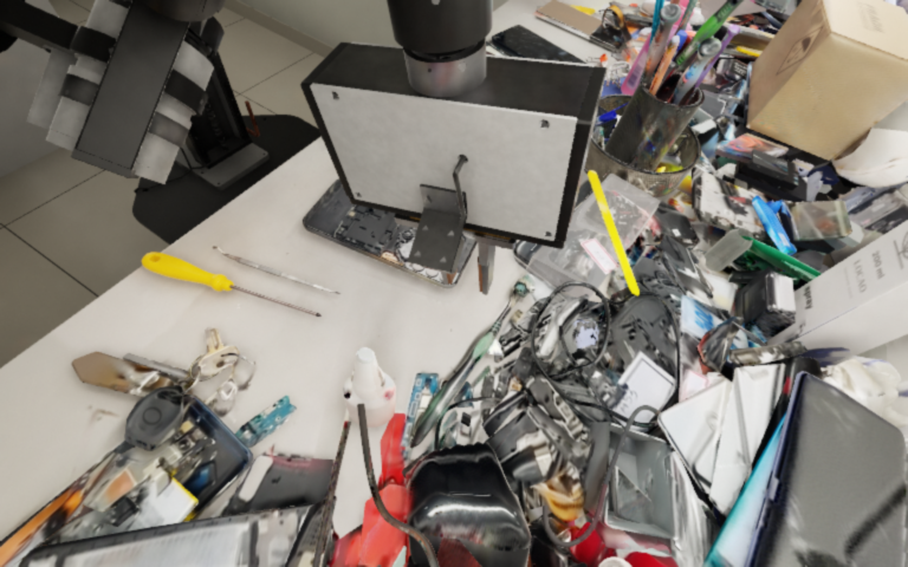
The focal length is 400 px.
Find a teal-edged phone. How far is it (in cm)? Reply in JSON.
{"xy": [724, 551], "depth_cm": 25.2}
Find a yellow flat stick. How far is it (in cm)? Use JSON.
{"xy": [614, 235], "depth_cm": 40.4}
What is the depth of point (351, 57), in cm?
20.8
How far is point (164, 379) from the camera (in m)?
0.30
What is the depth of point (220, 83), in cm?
91.9
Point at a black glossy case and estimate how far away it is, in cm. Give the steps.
Location: (492, 513)
Endpoints: (406, 506), (520, 503)
Span in the image = √((520 - 406)² + (506 - 503)²) = 114 px
Physical span ≈ 7.7 cm
Depth = focal length · physical span / span in the image = 400 · 7.7 / 114 = 27.0 cm
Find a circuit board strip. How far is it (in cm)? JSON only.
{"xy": [272, 418], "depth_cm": 30.5}
